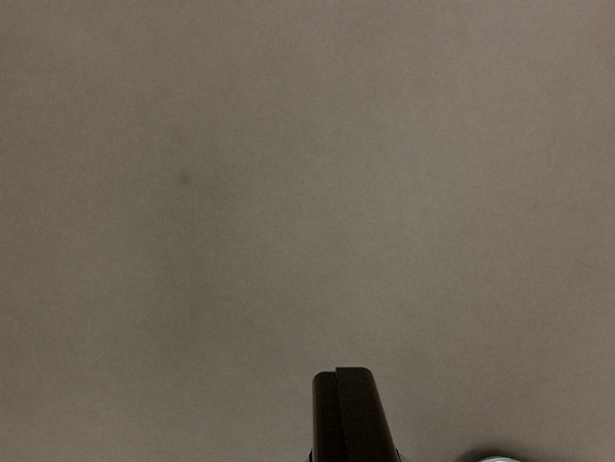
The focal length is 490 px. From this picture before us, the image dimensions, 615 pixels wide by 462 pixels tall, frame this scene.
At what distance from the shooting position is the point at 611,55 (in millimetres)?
183

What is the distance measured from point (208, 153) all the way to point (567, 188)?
15.3 cm

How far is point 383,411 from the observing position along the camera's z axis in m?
0.069

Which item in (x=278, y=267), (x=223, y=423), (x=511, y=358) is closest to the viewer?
(x=278, y=267)

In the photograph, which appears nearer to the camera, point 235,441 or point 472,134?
point 472,134

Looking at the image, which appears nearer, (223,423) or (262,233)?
(262,233)

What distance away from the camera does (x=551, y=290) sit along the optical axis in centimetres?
23.9

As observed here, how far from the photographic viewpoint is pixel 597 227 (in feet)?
0.724

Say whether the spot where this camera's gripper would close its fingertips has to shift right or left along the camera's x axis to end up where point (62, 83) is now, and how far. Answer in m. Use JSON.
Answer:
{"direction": "left", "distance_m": 0.100}

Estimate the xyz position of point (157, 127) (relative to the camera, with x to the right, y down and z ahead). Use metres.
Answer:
(-0.060, -0.042, 0.197)

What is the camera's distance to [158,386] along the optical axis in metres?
0.274

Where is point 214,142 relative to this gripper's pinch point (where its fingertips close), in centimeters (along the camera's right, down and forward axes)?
(-4.4, -6.9, 11.3)

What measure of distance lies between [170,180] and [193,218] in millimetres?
20

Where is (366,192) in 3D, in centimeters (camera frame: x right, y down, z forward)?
(2.5, -1.7, 21.2)

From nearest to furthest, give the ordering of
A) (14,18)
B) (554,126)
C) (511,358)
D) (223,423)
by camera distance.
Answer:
(14,18) < (554,126) < (511,358) < (223,423)

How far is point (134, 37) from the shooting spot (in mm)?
179

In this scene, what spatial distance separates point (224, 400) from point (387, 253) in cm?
13.1

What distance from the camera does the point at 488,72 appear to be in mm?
186

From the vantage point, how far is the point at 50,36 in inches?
7.05

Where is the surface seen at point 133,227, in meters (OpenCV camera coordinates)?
(-0.078, -0.002, 0.221)

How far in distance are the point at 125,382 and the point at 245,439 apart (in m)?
0.080

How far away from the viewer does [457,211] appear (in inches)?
8.52

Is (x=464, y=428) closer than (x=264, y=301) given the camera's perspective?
No

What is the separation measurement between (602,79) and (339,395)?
178mm

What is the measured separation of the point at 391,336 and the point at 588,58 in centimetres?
15.2

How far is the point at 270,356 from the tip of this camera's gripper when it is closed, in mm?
180

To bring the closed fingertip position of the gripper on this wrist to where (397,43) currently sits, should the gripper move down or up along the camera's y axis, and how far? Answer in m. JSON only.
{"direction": "up", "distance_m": 0.102}
